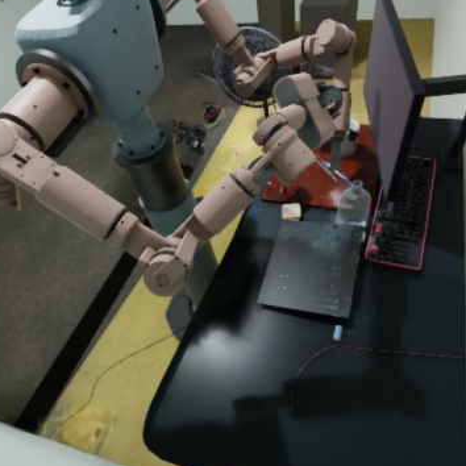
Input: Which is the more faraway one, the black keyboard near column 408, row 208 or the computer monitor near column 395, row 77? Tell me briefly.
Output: The black keyboard.
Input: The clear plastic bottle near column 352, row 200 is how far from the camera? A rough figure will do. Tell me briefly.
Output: Looks like 100 cm.
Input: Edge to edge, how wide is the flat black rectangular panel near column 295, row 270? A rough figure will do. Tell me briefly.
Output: Best guess: 24 cm.
